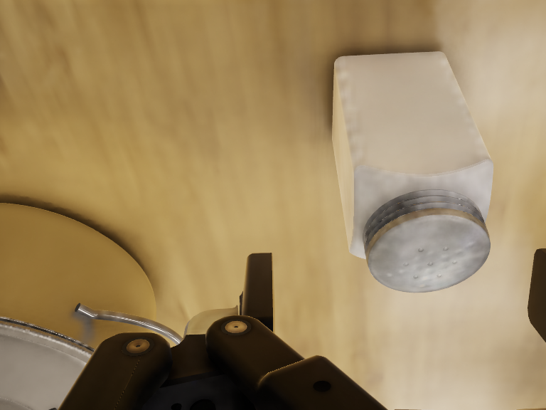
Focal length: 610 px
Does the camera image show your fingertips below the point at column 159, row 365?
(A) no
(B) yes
A
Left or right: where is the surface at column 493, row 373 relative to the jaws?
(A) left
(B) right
B
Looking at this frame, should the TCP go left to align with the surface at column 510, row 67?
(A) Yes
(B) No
B
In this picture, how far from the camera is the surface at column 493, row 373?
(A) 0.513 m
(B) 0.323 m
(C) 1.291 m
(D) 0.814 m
B
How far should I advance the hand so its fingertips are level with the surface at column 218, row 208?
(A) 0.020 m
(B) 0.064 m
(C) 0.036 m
B
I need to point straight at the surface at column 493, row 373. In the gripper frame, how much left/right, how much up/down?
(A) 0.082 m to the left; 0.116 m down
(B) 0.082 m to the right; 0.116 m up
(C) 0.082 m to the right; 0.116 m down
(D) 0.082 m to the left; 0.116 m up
C
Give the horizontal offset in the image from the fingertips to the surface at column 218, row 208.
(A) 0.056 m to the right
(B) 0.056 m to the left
B
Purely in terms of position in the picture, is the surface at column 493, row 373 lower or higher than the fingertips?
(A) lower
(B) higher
A
